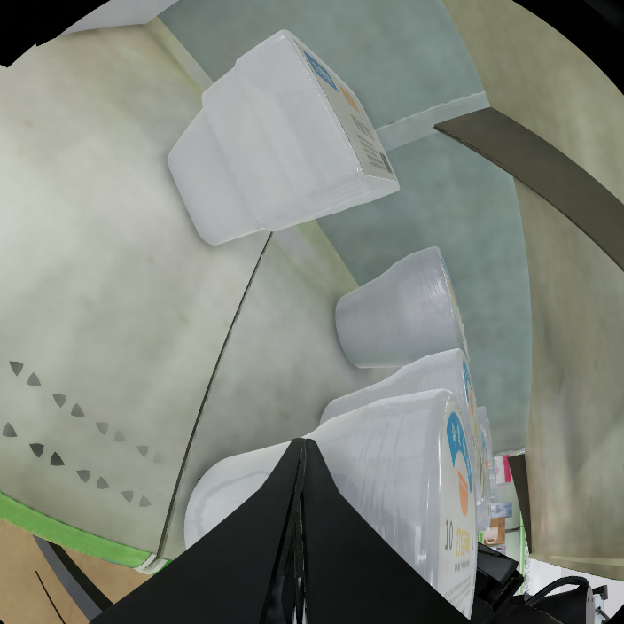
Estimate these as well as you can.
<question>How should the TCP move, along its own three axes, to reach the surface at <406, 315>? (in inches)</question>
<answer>Right: 3.8 inches, down: 1.1 inches, forward: 8.5 inches.</answer>
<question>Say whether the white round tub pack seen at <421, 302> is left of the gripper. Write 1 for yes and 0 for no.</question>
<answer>0</answer>
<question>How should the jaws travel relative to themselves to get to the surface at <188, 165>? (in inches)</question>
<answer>Left: 3.2 inches, up: 4.3 inches, forward: 5.5 inches.</answer>
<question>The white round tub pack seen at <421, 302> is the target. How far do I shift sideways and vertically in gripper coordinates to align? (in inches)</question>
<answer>Right: 4.3 inches, down: 0.5 inches.</answer>
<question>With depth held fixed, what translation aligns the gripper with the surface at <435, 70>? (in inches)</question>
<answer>Right: 5.3 inches, up: 9.5 inches.</answer>
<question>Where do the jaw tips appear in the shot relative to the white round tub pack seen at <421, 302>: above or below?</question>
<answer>Below.</answer>
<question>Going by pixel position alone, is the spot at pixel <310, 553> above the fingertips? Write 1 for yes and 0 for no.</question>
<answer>0.</answer>
